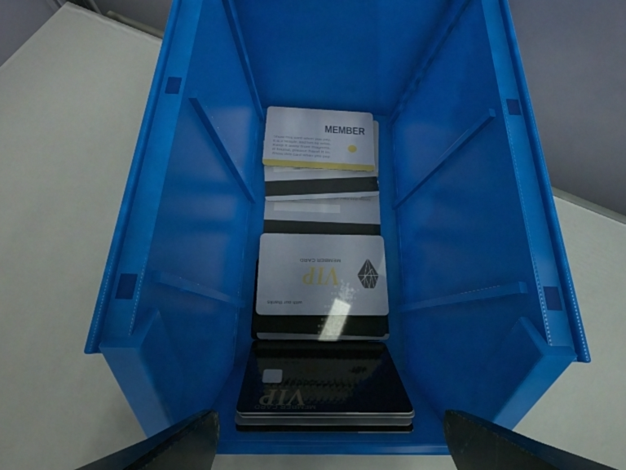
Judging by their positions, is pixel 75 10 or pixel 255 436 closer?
pixel 255 436

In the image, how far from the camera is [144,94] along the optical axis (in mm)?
251

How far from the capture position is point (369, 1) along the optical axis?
17.2 centimetres

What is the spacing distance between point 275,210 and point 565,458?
18.7cm

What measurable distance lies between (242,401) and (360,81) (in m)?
0.222

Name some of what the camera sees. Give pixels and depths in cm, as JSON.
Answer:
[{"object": "black card", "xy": [280, 368], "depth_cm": 16.7}]

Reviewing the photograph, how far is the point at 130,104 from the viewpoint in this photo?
24.7 centimetres

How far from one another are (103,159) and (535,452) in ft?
0.949

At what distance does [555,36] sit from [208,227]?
235 millimetres

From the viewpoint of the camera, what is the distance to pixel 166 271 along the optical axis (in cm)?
11.0

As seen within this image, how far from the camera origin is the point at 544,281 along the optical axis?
10.3 centimetres

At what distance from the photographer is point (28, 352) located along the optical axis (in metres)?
0.187

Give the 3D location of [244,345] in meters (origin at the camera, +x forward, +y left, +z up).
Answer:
(0.192, 0.044, -0.071)

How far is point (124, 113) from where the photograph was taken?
244 mm

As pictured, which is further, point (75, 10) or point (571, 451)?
point (75, 10)

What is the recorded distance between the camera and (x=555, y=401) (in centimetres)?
19.5

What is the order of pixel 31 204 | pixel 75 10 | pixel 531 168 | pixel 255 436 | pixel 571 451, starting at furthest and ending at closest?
pixel 75 10 > pixel 31 204 > pixel 571 451 > pixel 255 436 > pixel 531 168

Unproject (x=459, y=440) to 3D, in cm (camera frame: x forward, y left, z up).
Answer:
(10.3, -5.0, -7.1)
